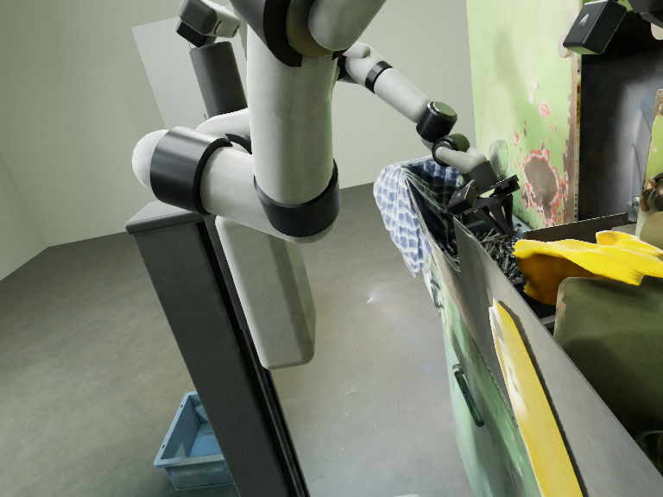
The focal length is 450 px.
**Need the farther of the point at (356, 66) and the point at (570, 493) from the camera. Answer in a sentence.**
Between the point at (356, 66) and the point at (570, 493), the one lying at greater depth is the point at (356, 66).

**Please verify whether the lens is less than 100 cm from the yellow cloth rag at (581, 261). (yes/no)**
yes

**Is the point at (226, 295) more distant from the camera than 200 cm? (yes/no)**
no

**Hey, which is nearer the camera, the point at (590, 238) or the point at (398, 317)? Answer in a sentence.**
From the camera's viewpoint, the closer of the point at (590, 238) and the point at (398, 317) is the point at (590, 238).

